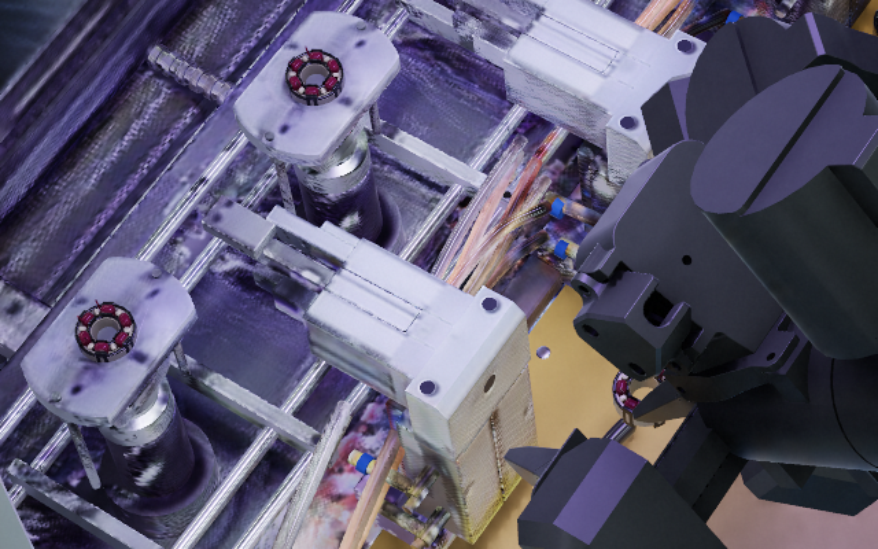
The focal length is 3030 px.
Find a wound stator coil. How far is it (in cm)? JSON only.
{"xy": [126, 330], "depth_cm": 130.9}
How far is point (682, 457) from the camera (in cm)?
93.7
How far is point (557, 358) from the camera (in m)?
1.465
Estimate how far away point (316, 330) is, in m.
1.311
